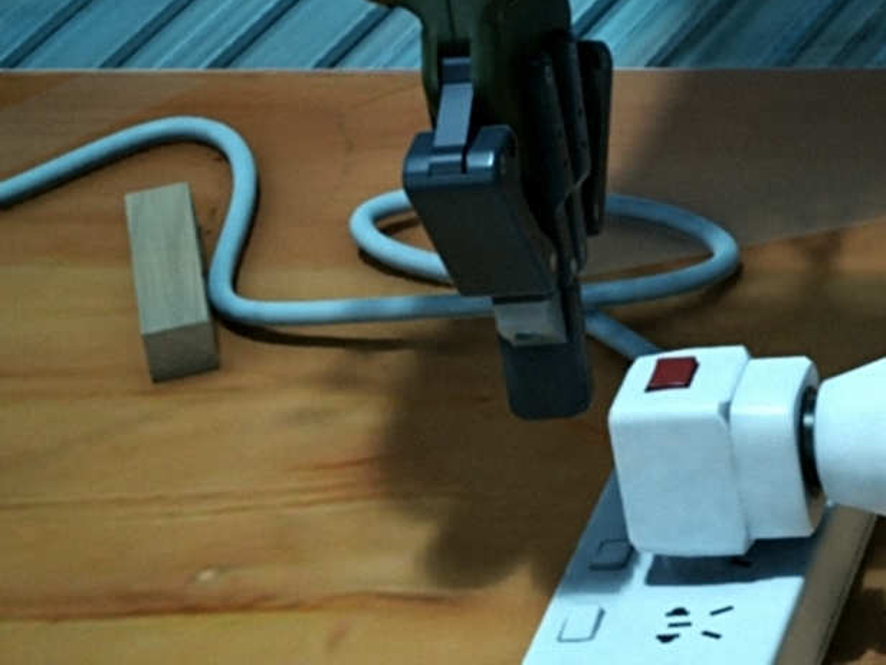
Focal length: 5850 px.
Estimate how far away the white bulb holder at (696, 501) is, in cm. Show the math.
Physical size ≈ 6.1 cm
Edges: (709, 348), (726, 566)
Apparent size = √((726 - 709)² + (566 - 348)²) = 219 px
Depth = focal length × physical size / apparent size = 5850 × 6.1 / 219 = 162.9 cm
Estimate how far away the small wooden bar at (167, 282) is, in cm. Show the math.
Physical size ≈ 2.3 cm
Edges: (135, 287), (205, 277)
Apparent size = √((205 - 135)² + (287 - 277)²) = 71 px
Depth = focal length × physical size / apparent size = 5850 × 2.3 / 71 = 189.5 cm
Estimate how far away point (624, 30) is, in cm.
211.5
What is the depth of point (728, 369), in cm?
162.5
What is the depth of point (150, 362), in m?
1.890
